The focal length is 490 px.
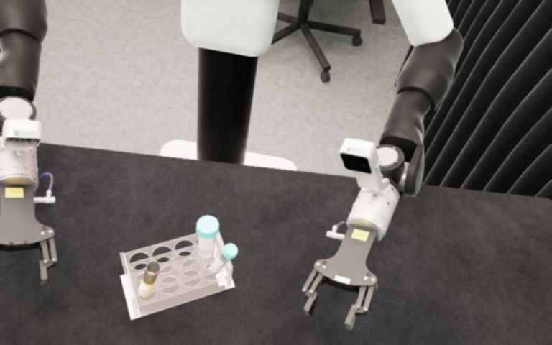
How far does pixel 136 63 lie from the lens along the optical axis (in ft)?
7.535

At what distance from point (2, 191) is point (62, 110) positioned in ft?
4.887

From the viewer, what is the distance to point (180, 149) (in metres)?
1.684

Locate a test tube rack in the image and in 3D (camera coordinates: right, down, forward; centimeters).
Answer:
[181,276], at (-14.0, 15.4, 72.9)

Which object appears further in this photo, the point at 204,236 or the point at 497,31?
the point at 497,31

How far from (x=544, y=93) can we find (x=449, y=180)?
502mm

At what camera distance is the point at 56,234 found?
824mm

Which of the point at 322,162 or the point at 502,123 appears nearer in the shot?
the point at 502,123

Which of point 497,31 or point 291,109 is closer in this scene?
point 497,31

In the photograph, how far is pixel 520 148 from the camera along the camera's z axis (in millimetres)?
1248

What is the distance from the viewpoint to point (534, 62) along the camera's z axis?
1259 mm

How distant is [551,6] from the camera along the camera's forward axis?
4.069 ft

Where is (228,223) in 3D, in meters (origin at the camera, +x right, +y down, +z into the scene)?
(-0.084, 0.091, 0.880)

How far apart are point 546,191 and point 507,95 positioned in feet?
1.112

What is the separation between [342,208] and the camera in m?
0.932

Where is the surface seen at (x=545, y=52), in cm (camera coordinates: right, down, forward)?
(67.2, -30.0, 123.0)

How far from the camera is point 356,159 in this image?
24.44 inches

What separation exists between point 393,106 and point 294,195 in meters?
0.246
